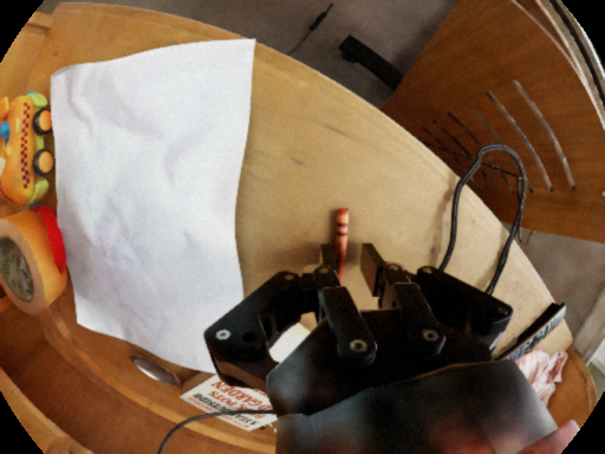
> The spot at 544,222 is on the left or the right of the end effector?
Right.
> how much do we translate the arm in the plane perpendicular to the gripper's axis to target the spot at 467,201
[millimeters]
108 mm to the right, 41 mm up.
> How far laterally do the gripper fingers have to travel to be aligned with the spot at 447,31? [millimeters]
118 mm to the right.
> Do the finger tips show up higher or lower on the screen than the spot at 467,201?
Lower.
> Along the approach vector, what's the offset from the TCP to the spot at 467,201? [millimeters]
Roughly 12 mm.
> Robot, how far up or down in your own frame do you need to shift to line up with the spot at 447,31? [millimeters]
216 mm up.
